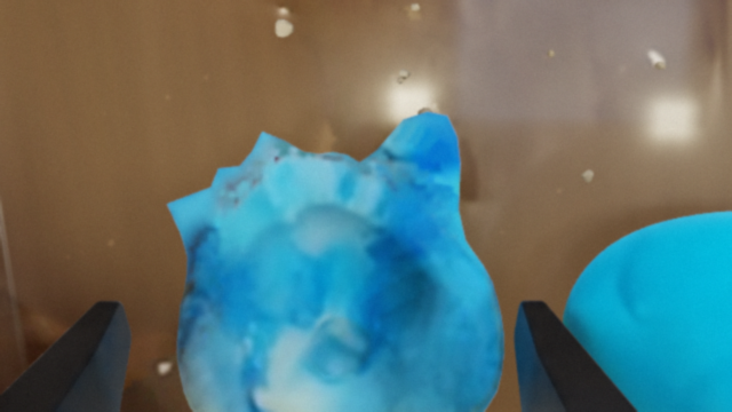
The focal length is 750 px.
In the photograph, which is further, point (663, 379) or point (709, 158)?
point (709, 158)

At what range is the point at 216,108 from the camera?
0.159 meters

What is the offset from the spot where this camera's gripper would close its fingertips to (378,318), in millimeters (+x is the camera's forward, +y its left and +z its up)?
(11, -10, -1)

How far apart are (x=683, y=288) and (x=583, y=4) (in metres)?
0.063

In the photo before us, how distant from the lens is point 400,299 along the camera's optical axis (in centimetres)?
14.5

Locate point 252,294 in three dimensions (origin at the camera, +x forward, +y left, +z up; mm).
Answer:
(144, 22, -17)

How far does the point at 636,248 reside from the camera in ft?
0.450

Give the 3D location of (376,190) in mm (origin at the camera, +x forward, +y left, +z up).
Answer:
(141, -2, 3)

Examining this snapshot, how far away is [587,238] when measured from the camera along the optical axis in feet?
0.529

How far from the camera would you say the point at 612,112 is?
0.158 m

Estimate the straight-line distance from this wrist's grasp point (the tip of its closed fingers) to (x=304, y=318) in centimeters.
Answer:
1.3

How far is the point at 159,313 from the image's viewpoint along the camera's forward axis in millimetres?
164

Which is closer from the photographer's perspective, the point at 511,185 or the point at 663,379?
the point at 663,379

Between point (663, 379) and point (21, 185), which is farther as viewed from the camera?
point (21, 185)

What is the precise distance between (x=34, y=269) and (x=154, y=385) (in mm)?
36

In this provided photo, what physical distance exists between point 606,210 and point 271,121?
0.074 m

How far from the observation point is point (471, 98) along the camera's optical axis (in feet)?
0.520

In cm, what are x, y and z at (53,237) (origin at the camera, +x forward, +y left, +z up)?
(16.3, 6.8, -0.7)

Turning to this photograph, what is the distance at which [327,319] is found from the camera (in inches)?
5.82

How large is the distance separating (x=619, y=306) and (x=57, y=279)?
117 millimetres

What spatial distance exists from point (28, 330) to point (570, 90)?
12.9 centimetres

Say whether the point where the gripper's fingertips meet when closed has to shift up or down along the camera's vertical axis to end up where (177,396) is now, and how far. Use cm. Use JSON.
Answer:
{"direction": "down", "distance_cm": 2.2}

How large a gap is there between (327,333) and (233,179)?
3.6 centimetres

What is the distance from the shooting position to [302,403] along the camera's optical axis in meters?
0.144

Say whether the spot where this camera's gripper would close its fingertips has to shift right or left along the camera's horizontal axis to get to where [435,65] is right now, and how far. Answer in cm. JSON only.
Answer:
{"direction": "right", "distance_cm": 2.2}
